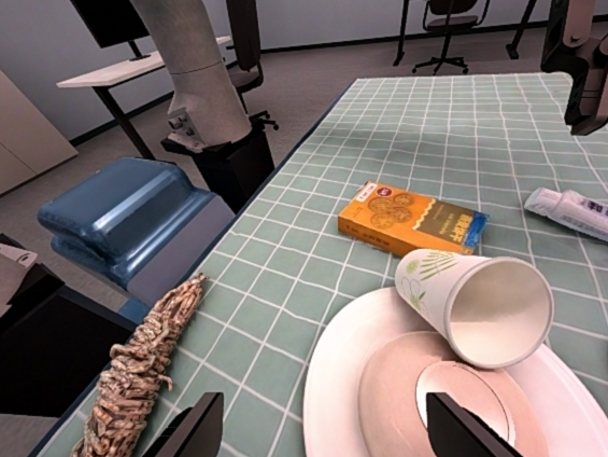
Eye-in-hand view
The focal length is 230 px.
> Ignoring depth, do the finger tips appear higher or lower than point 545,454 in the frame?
Higher
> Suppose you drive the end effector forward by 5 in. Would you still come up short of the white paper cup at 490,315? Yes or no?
No
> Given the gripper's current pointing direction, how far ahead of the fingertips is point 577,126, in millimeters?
31 mm
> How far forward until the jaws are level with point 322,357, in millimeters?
104 mm
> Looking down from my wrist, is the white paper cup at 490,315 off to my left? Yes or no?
No
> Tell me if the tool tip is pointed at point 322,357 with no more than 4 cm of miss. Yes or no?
Yes
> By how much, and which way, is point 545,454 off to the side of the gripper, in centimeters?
12.3 cm to the right
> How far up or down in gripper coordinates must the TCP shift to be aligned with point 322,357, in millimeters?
20 mm down
